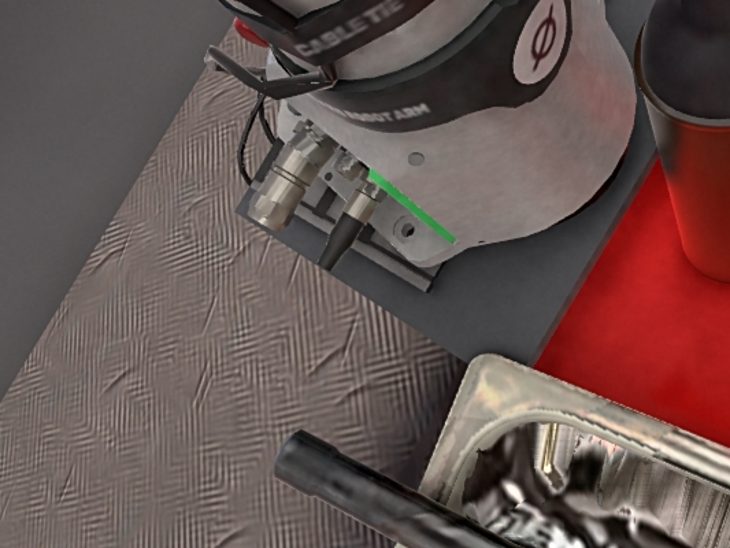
Operator: Estimate the distance from the camera to the surface at (x=715, y=48). Report lengths in centimeters. Round it. Answer in JSON.
Robot: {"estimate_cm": 18}
Operator: how far away is the surface at (x=477, y=132) from the camera in this shot
Report lengths in centimeters. Round it. Answer in JSON.
Robot: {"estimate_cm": 27}
Operator: Tell me the distance from the viewpoint to the surface at (x=612, y=214). Report lengths in centimeters. Round it. Answer in JSON.
Robot: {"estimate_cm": 35}
Operator: Can you tell how far the surface at (x=589, y=510) is from the camera (centimeters)? Round it. Answer in JSON.
Robot: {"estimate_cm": 35}
Operator: nearer the camera? the surface at (x=326, y=234) or the surface at (x=391, y=525)
Answer in JSON.
Robot: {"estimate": "surface at (x=391, y=525)"}
Operator: Camera distance of the surface at (x=471, y=300) (centimeters)? Round it. Answer in JSON.
Robot: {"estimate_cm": 37}
